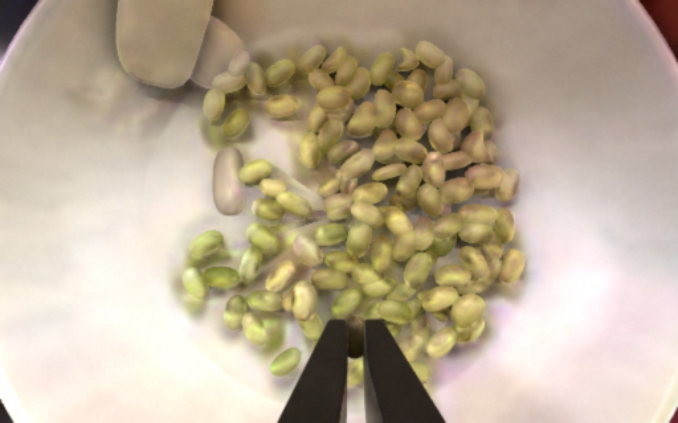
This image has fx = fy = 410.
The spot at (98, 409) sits 11.7 centimetres from the camera.
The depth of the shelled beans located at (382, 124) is 13.8 centimetres.
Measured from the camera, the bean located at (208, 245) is 13.9 centimetres away.
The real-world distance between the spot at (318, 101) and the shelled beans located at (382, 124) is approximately 2.3 centimetres.
